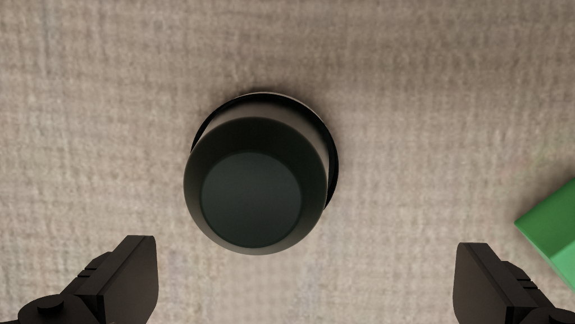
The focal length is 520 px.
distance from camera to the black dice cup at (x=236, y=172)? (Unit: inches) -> About 9.1 inches
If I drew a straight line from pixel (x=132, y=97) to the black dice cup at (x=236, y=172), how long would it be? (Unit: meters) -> About 0.101 meters
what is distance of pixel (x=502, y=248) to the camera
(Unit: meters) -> About 0.311 meters
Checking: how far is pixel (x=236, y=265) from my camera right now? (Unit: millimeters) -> About 321 millimeters
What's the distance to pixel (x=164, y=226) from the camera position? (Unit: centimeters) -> About 31.6 centimeters
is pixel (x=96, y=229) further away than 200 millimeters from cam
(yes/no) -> Yes
